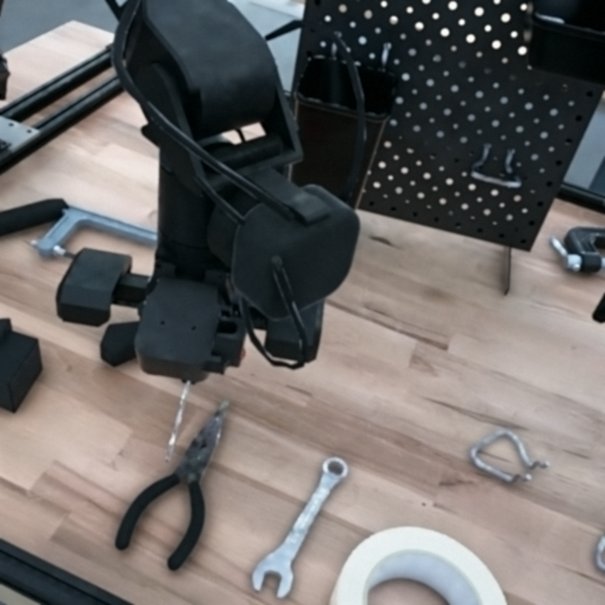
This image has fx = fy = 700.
I want to know how far the silver wrench @ (x=279, y=566) is from the spot at pixel (x=599, y=330). Give it in m. Roughly is fine. Answer in a sentence. They're about 0.45 meters apart.
Which is at a greater distance from the camera, the spot at pixel (x=454, y=298) or the spot at pixel (x=91, y=349)? Answer in a sentence. It's the spot at pixel (x=454, y=298).
Compute the depth of the spot at pixel (x=131, y=250) in camera coordinates. Give it in m. Roughly is fine. Answer in a sentence. I'd estimate 0.73 meters.
Report the depth difference of the grey hacksaw @ (x=81, y=217) with respect to the silver wrench @ (x=279, y=566). Give it in m. Roughly is fine. Tell me briefly. Approximately 0.24 meters.
